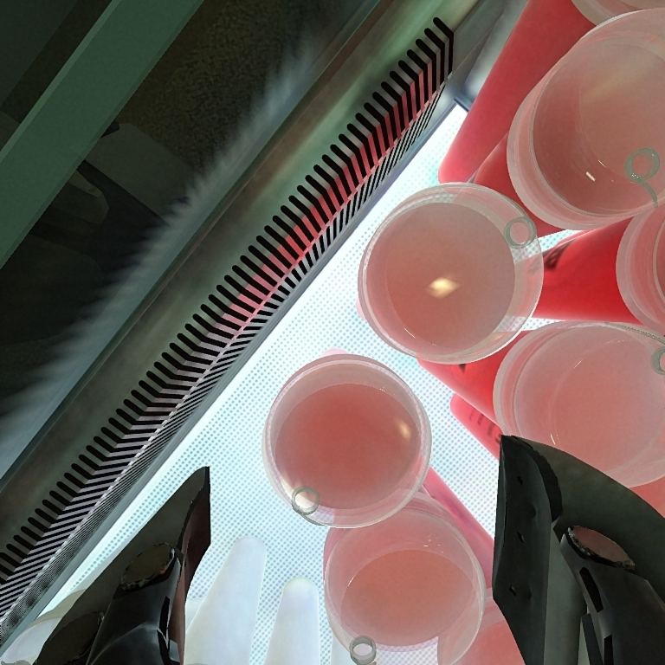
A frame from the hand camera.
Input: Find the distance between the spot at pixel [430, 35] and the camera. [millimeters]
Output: 186 mm
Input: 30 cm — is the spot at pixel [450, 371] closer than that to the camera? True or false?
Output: True
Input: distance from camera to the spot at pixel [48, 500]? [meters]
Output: 0.204 m
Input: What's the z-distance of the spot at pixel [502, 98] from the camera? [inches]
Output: 6.6 in
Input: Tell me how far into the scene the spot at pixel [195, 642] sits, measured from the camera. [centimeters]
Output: 19.9 cm
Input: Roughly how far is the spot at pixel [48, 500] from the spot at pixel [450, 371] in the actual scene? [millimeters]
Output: 412 mm
